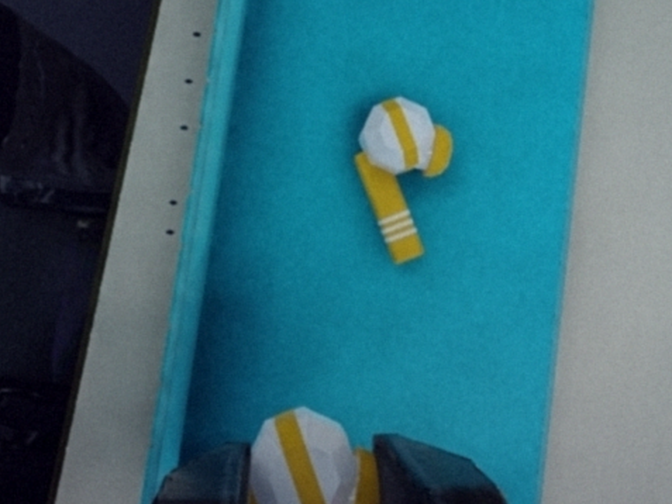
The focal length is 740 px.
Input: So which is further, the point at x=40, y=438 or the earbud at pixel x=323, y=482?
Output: The point at x=40, y=438.
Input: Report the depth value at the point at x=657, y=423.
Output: Approximately 0.160 m.
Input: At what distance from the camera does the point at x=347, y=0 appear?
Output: Approximately 0.156 m.
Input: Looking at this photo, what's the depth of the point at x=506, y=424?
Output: Approximately 0.155 m.
